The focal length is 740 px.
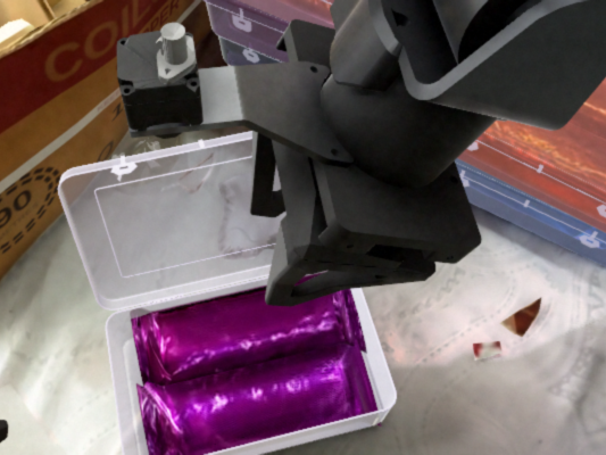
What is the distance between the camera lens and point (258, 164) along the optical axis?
33.9cm

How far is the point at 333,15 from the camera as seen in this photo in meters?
0.28

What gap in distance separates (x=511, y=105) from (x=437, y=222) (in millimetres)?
59

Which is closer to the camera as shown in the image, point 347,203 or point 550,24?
point 550,24

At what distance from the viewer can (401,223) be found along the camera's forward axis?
26.6cm

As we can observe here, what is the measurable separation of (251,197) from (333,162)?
4.04 inches

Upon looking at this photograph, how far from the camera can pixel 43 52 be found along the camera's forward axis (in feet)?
1.24

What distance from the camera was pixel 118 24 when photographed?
0.41m

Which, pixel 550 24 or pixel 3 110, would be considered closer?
pixel 550 24

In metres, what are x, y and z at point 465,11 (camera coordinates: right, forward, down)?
(0.046, 0.211, -0.061)

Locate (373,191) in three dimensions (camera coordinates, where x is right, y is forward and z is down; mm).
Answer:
(25, 268, -13)

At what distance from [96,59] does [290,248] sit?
0.21 metres

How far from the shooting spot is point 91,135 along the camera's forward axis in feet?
1.56

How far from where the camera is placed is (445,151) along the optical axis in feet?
0.86

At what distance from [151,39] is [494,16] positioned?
0.353 feet

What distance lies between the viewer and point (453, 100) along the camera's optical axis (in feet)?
0.74

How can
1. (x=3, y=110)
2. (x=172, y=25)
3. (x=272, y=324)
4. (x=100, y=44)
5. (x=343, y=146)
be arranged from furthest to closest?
(x=272, y=324) → (x=100, y=44) → (x=3, y=110) → (x=343, y=146) → (x=172, y=25)
